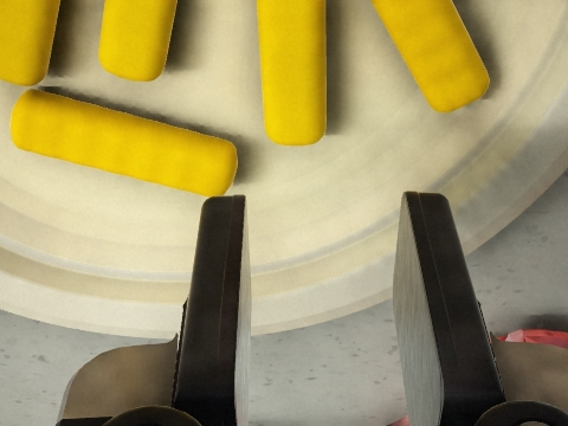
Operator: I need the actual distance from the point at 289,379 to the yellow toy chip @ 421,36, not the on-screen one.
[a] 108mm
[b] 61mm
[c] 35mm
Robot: [a]
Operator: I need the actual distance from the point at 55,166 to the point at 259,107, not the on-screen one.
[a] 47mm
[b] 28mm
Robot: [a]
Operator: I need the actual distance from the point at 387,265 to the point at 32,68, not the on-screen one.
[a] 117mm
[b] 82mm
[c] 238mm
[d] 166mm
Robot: [b]
